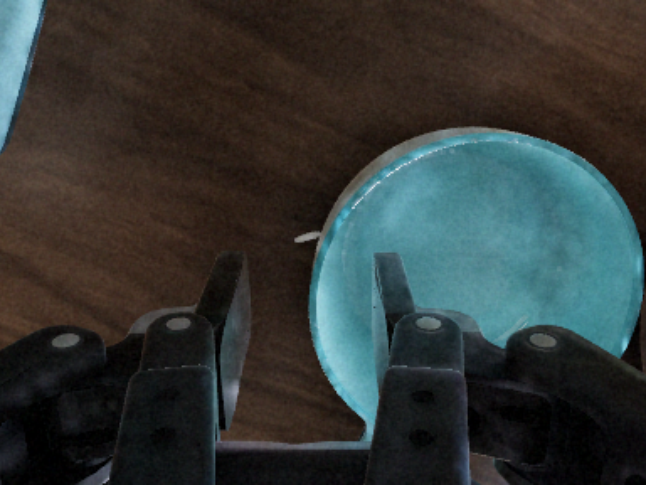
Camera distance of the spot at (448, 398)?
91 mm

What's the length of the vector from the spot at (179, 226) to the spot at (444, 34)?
89 mm

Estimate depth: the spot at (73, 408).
114 mm

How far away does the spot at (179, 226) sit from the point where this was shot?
188 mm

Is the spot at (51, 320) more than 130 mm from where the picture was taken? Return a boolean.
true

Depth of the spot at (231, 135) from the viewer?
185 mm

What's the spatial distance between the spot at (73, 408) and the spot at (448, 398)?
63 mm

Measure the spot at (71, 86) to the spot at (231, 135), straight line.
42 mm

